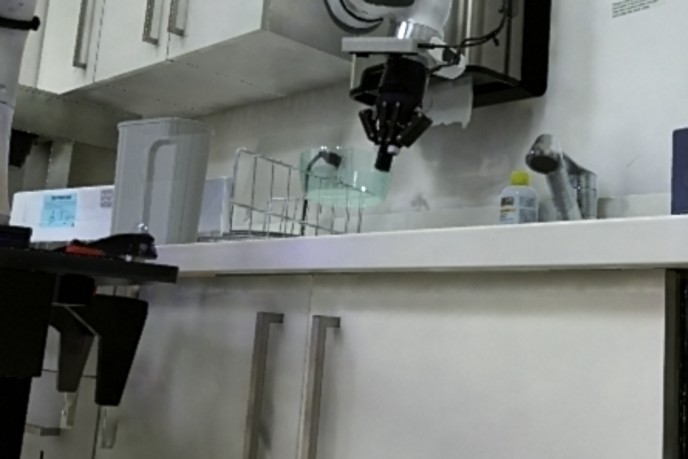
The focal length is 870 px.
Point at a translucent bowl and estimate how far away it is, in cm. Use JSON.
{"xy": [365, 187], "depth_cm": 132.6}
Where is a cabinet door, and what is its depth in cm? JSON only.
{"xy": [483, 439], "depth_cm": 80.7}
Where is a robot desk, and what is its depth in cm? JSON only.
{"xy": [3, 320], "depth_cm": 86.3}
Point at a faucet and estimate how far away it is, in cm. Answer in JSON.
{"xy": [557, 180], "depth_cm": 125.4}
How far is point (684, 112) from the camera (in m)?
1.410
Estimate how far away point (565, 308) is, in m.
0.772
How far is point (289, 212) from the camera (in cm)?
205.4
